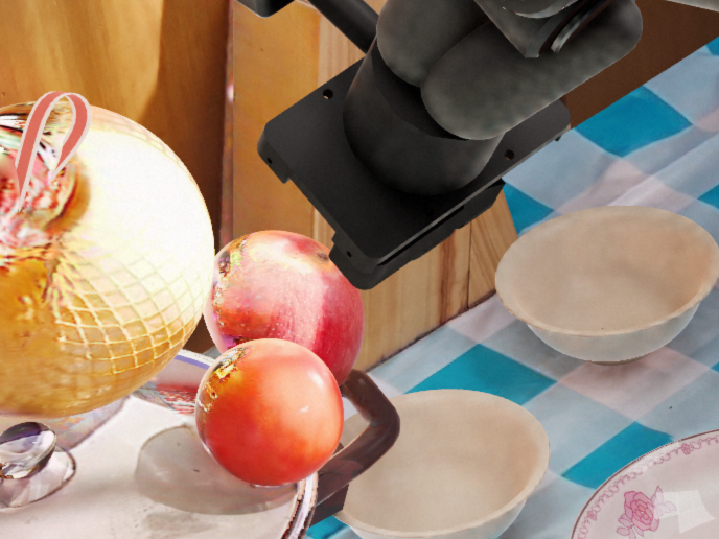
Query: Can you tell how far the red tomato at (299, 420) is from the camera? (Unit: meters) Leave out the unit.
Result: 1.79
Query: What distance is the round yellow ball at (46, 230) from the camera at? (Unit: meters) Leave out the unit.
Result: 1.78
Query: Of the spot at (113, 358) and the spot at (528, 31), which lies nearer to the camera?
Result: spot at (528, 31)
Query: Estimate the distance between the camera and the spot at (392, 251). (Unit: meters) Leave out the unit.
Result: 1.42
Query: From where this photo was taken, how far away is the spot at (91, 290)? (Unit: meters) Leave out the unit.
Result: 1.79
Query: I'd like to know the distance between the red tomato at (299, 420) and the spot at (37, 178). (Unit: meters) Leave out the unit.
Result: 0.16
Query: Depth of the spot at (146, 74) from the viewer? (Unit: meters) Leave out the unit.
Result: 1.96
